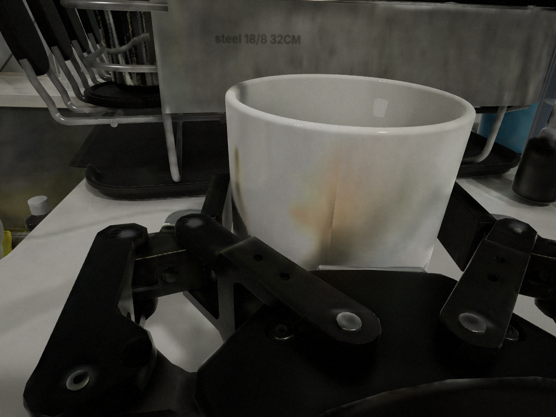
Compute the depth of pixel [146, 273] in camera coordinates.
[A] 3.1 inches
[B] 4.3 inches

[B] 4.3 inches

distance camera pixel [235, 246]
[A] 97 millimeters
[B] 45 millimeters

[A] 97 millimeters

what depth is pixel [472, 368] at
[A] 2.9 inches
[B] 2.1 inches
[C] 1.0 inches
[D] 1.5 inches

[A] 2.9 inches

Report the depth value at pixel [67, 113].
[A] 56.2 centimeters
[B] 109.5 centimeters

[A] 56.2 centimeters

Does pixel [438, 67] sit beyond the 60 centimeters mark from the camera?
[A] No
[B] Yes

[A] No

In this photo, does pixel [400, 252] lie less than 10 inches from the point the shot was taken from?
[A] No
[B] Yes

[B] Yes

